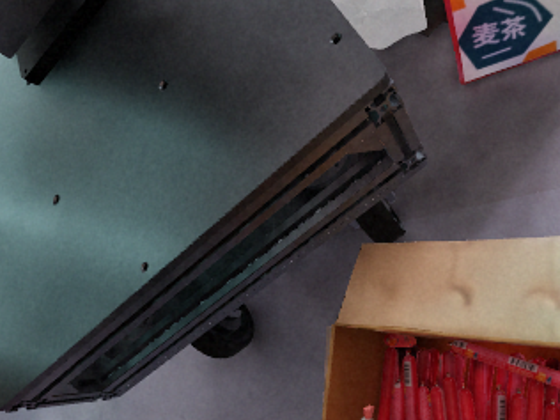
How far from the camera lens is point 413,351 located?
429 millimetres

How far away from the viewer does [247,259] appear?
41.4cm

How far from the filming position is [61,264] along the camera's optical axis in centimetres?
43.4

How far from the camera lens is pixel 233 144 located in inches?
13.30

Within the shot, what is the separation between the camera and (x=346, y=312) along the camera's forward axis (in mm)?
324

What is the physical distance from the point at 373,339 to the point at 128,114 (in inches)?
14.33

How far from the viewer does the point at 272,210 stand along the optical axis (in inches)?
13.11

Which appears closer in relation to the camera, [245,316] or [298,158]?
[298,158]

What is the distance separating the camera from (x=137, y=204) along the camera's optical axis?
389 mm

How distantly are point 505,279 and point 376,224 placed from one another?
0.232 meters

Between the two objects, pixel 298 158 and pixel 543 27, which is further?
pixel 543 27

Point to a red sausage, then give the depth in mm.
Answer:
(536, 369), 311 mm

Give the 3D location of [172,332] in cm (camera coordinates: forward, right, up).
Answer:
(44.4, -12.2, -15.7)

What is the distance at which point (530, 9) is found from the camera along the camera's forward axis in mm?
492

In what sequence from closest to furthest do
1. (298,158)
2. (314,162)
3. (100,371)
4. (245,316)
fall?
(298,158)
(314,162)
(100,371)
(245,316)

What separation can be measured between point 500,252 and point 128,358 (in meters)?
0.471

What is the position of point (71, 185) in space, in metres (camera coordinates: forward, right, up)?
(0.470, -0.219, 0.012)

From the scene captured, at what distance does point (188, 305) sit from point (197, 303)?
10 mm
